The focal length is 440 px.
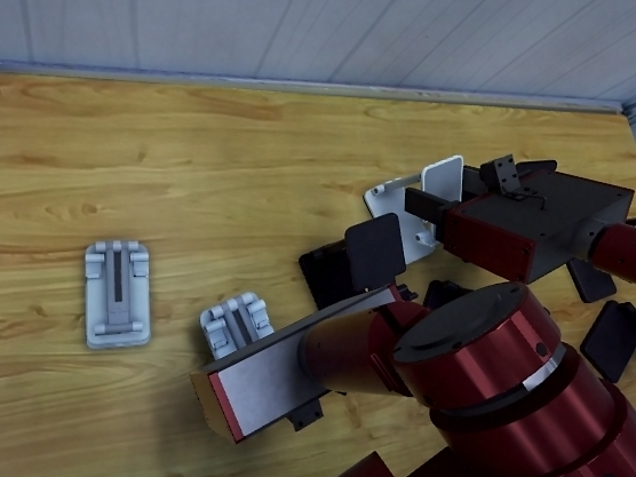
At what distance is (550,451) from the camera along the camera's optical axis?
6.09 inches

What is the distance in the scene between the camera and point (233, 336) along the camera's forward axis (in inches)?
16.58

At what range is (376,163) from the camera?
0.648 meters

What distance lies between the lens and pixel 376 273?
47.7 centimetres

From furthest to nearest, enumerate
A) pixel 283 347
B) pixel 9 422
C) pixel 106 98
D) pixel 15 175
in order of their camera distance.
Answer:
pixel 106 98 → pixel 15 175 → pixel 9 422 → pixel 283 347

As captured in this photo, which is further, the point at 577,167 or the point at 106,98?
the point at 577,167

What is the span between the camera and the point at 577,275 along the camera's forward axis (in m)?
0.739

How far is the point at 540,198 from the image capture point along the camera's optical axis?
0.446 meters

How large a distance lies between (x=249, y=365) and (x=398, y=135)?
492 mm

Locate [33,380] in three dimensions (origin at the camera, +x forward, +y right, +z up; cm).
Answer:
(39.2, -28.1, -14.1)

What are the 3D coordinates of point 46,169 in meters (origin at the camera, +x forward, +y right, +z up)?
(0.445, -0.305, 0.077)

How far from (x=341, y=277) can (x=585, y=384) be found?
40.6 centimetres

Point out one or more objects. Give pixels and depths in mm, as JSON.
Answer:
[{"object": "phone stand", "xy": [125, 308], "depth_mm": 426}]

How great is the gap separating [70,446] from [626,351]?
2.484ft

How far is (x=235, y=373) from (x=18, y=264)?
30.1cm

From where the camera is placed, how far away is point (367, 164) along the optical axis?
0.640 m

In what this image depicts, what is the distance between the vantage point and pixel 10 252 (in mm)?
409

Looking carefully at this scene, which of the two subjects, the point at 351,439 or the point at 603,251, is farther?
the point at 351,439
